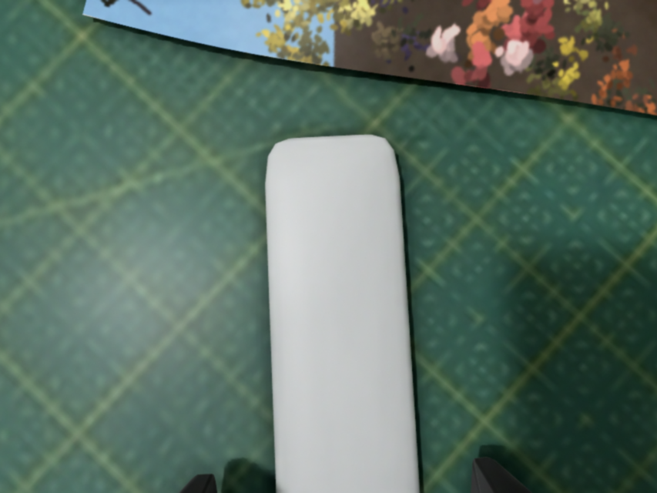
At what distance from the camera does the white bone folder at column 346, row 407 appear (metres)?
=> Estimated at 0.106 m.
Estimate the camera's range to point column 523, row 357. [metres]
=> That's 0.112 m.
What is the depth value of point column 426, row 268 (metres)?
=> 0.114 m or so.
